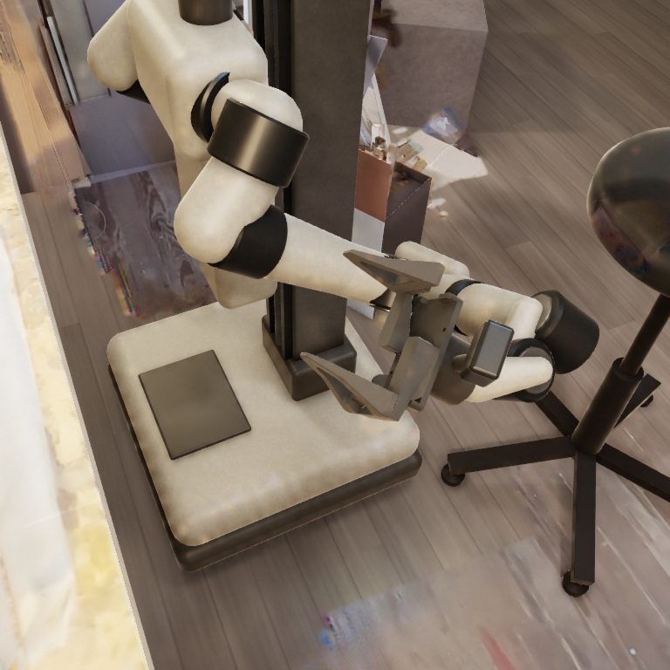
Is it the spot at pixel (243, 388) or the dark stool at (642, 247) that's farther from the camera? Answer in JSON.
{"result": "spot at pixel (243, 388)"}
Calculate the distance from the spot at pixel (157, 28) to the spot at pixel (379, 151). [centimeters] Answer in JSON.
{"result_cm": 76.2}
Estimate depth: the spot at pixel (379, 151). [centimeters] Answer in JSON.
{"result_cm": 151.5}
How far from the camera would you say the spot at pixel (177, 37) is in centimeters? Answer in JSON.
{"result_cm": 79.2}
